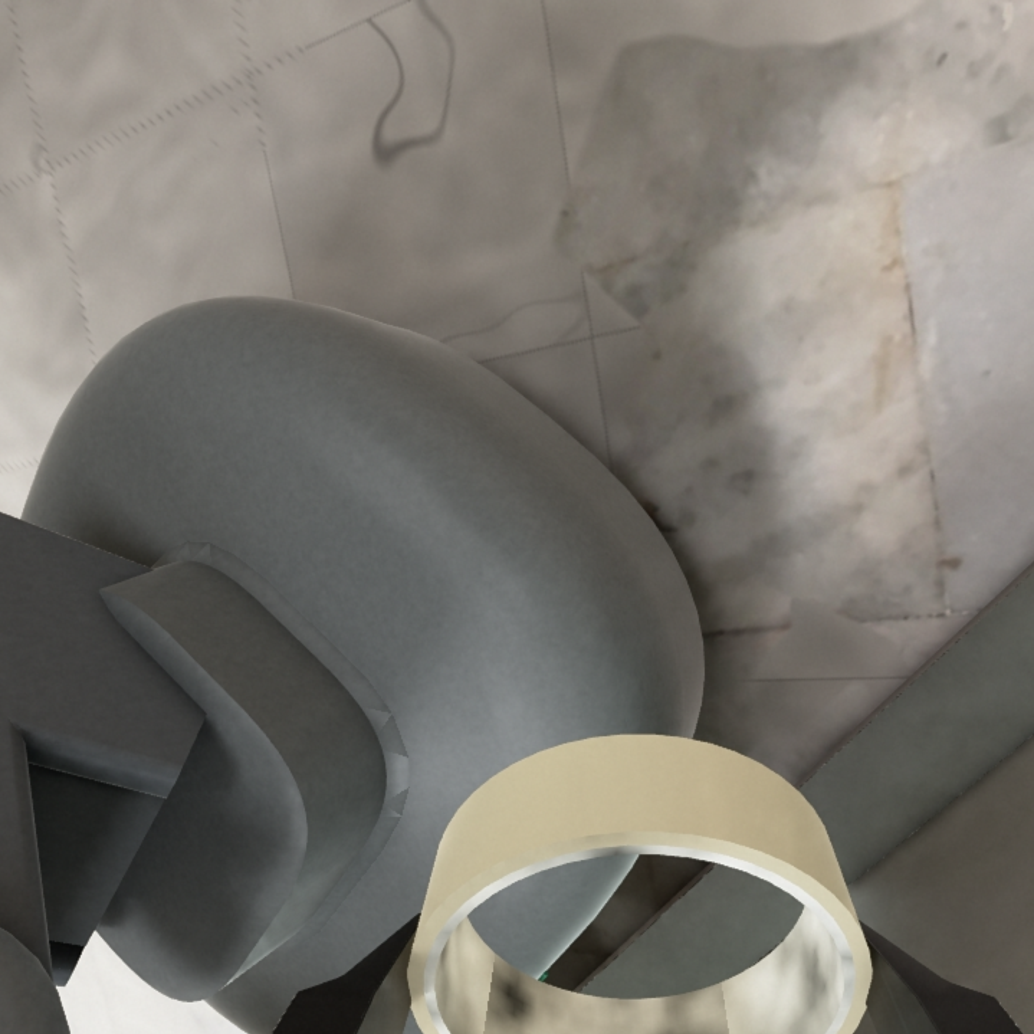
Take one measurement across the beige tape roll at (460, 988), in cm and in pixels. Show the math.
True span ≈ 7.5 cm
Edges: (419, 919), (858, 919)
Apparent span = 858 - 419 = 439 px
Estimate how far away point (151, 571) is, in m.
0.44
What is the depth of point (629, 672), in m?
0.42
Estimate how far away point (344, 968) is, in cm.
49.5
